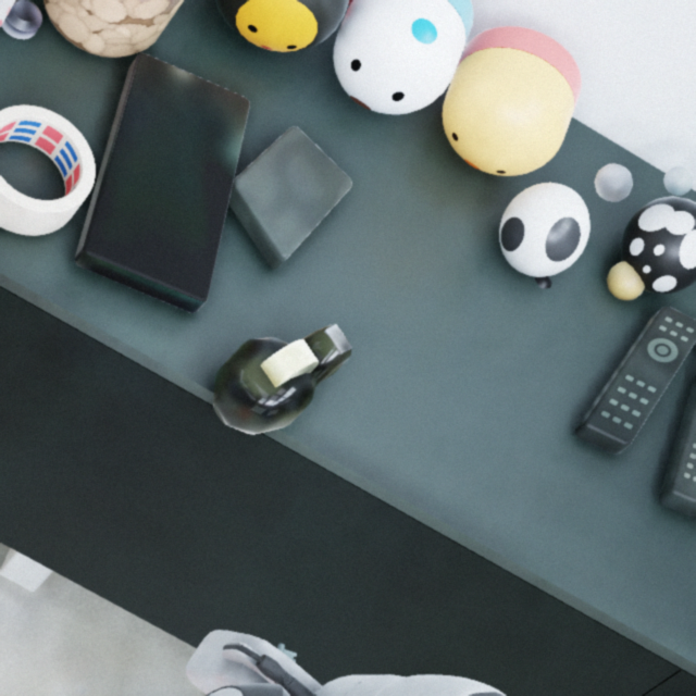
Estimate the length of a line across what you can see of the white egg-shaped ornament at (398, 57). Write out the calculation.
Physical size: about 10.3 cm
Edges: (332, 57), (460, 57)
Size in pixels = 460 - 332 = 128 px
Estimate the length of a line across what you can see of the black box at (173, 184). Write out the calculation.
Physical size: about 10.4 cm
Edges: (101, 164), (229, 200)
Size in pixels = sqrt((229 - 101)^2 + (200 - 164)^2) = 133 px
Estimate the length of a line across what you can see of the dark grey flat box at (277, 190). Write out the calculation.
Physical size: about 7.0 cm
Edges: (250, 164), (315, 227)
Size in pixels = sqrt((315 - 250)^2 + (227 - 164)^2) = 91 px
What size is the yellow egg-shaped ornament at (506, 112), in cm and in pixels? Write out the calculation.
Physical size: about 10.3 cm
Edges: (485, 171), (528, 53)
Size in pixels = sqrt((528 - 485)^2 + (171 - 53)^2) = 126 px
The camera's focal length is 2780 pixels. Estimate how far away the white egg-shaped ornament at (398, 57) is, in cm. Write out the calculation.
Distance = focal length * physical size / size in pixels = 2780 * 10.3 / 128 = 223.7 cm
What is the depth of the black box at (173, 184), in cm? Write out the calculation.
Distance = focal length * physical size / size in pixels = 2780 * 10.4 / 133 = 217.4 cm
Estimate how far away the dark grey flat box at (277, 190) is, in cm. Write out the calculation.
Distance = focal length * physical size / size in pixels = 2780 * 7.0 / 91 = 213.8 cm
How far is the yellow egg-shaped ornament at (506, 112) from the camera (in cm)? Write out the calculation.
Distance = focal length * physical size / size in pixels = 2780 * 10.3 / 126 = 227.3 cm
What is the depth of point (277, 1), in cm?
218.9
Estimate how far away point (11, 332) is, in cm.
211.3
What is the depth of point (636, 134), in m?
2.40
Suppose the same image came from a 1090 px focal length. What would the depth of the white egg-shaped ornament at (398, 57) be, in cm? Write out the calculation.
Distance = focal length * physical size / size in pixels = 1090 * 10.3 / 128 = 87.7 cm
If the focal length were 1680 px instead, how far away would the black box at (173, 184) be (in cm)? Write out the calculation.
Distance = focal length * physical size / size in pixels = 1680 * 10.4 / 133 = 131.4 cm
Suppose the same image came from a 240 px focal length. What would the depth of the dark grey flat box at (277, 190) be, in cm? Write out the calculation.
Distance = focal length * physical size / size in pixels = 240 * 7.0 / 91 = 18.5 cm
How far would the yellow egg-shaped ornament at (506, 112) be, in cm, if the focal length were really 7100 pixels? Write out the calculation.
Distance = focal length * physical size / size in pixels = 7100 * 10.3 / 126 = 580.4 cm
